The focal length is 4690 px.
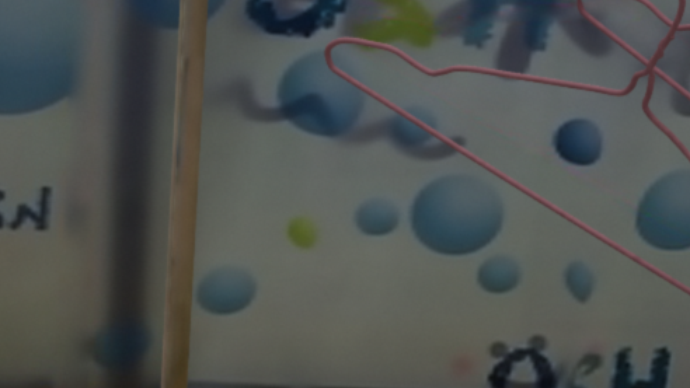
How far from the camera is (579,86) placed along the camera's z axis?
2.735 m

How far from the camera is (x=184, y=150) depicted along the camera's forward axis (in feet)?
8.838

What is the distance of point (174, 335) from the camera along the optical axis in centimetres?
277.7

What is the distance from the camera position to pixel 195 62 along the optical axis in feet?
8.715

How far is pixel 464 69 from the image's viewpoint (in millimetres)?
2777

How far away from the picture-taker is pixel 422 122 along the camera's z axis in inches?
110.94
